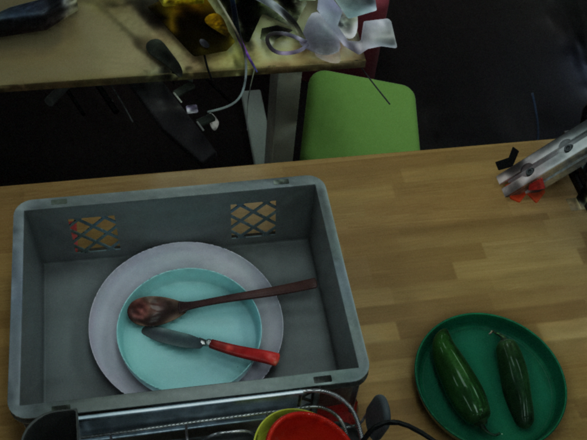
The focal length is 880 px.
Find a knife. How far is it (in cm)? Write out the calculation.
Pixel: (189, 342)
Opposite edges: (141, 330), (279, 360)
Apparent span = sqrt((279 - 141)**2 + (360 - 330)**2) = 141 px
Actual span ~ 18.4 cm
Distance = focal length * actual span / apparent span = 880 * 18.4 / 141 = 114.8 cm
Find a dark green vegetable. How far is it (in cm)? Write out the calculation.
Pixel: (518, 369)
Opposite edges: (504, 335), (526, 428)
Apparent span = sqrt((526 - 504)**2 + (428 - 335)**2) = 96 px
Actual span ~ 11.8 cm
Distance = focal length * actual span / apparent span = 880 * 11.8 / 96 = 108.2 cm
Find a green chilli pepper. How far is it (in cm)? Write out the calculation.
Pixel: (474, 411)
Opposite edges: (436, 334), (485, 433)
Apparent span = sqrt((485 - 436)**2 + (433 - 334)**2) = 110 px
Actual span ~ 13.1 cm
Distance = focal length * actual span / apparent span = 880 * 13.1 / 110 = 104.8 cm
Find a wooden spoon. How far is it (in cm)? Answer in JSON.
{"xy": [151, 311], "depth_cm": 114.0}
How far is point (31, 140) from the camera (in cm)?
234.2
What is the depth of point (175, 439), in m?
1.01
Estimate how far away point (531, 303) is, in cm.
117.2
